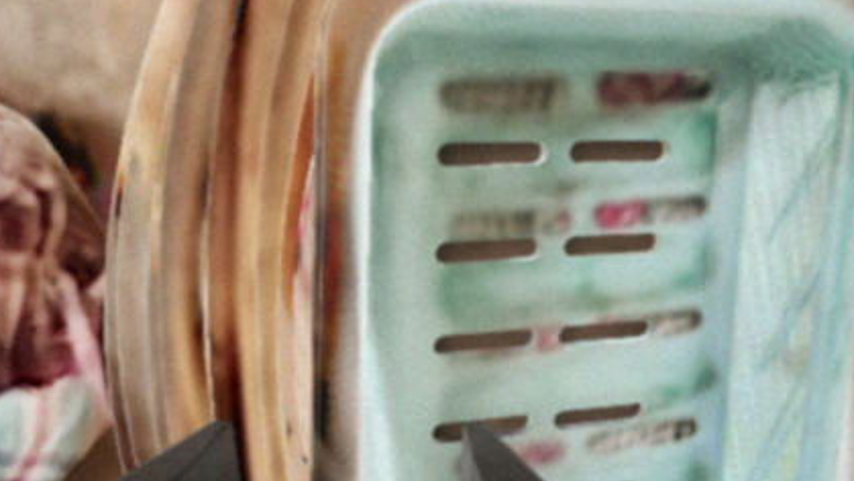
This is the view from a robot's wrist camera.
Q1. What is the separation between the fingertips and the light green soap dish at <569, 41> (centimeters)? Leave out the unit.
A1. 7.6

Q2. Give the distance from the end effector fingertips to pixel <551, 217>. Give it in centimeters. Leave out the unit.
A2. 5.7

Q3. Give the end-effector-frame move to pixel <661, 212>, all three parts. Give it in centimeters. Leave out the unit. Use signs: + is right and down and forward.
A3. (5.5, -1.9, 4.7)

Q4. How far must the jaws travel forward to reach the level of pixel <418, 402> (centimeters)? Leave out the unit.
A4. 2.7

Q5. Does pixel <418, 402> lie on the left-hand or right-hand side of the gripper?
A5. right

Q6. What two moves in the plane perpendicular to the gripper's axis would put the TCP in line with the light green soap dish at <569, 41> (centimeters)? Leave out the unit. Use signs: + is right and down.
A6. (3.5, -4.9)

